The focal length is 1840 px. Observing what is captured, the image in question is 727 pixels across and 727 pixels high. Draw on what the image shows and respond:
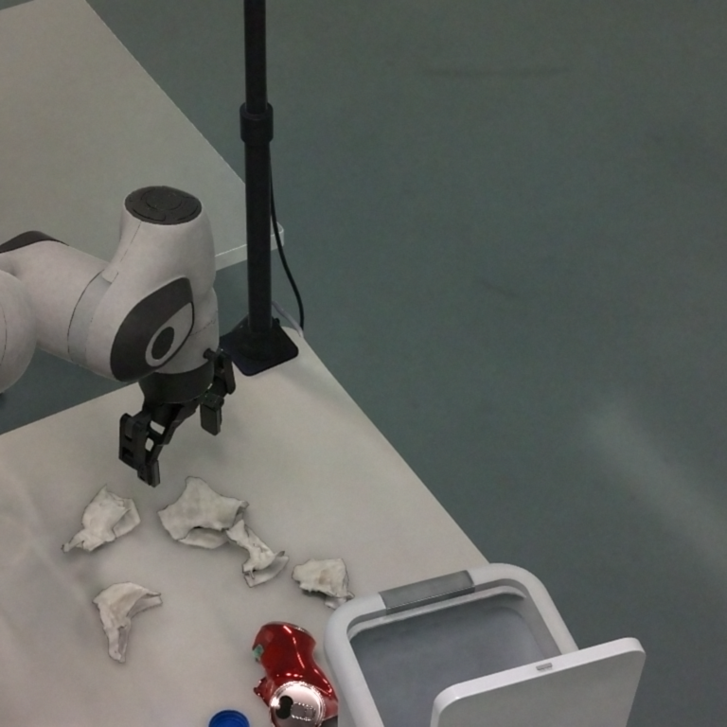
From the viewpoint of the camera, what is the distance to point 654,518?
2.971m

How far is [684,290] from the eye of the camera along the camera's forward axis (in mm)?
3358

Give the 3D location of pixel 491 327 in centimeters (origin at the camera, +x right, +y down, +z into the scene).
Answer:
(22.8, -6.5, 327.4)

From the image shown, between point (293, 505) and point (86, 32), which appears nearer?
point (293, 505)

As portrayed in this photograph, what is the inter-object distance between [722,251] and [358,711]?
2196 millimetres

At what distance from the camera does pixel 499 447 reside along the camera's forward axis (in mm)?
3070

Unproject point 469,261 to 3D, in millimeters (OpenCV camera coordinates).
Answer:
(195, -188, 3395)

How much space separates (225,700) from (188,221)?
489 mm

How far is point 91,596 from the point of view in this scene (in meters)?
1.890

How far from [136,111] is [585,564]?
1.022 m

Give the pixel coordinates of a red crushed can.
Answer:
[292,664]

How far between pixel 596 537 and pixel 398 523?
1.029 m

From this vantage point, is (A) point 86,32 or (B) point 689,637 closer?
(A) point 86,32

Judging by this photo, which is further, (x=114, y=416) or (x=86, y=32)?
(x=86, y=32)

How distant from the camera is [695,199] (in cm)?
354.2

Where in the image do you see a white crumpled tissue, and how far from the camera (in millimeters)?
(178, 514), 1956 millimeters

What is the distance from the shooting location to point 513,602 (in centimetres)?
151.3

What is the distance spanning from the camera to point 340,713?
151.2 centimetres

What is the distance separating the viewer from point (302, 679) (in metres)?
1.797
